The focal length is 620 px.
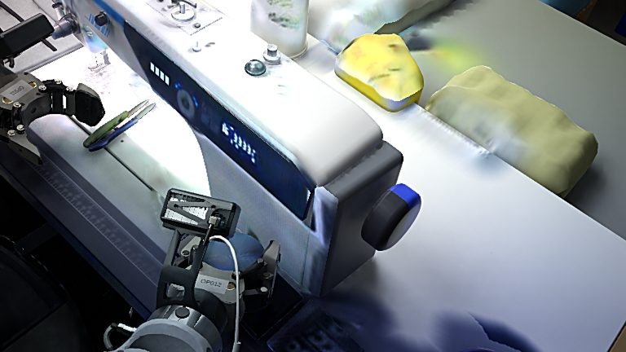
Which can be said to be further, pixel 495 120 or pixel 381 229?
pixel 495 120

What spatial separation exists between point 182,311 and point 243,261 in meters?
0.152

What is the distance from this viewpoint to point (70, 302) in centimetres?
118.8

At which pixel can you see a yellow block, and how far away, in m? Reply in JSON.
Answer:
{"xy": [397, 84], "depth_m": 0.956}

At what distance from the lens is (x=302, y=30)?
1.010m

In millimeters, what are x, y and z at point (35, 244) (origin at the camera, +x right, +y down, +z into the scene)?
(-690, 169, 1546)

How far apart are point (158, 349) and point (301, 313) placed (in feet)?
0.727

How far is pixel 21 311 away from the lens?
4.033 ft

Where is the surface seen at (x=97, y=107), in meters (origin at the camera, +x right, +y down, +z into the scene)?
(-0.286, -0.090, 0.824)

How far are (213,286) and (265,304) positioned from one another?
0.060 m

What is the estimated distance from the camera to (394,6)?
114.7cm

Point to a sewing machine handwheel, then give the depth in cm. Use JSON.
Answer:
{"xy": [397, 215], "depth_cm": 62.0}

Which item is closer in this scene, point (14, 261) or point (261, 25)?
point (261, 25)

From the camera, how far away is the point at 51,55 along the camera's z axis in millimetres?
965

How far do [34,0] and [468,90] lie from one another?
0.733 m

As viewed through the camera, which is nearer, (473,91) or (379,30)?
(473,91)

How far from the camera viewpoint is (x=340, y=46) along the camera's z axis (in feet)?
3.574

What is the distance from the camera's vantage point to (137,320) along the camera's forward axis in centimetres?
143.2

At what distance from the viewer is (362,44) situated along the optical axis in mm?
1003
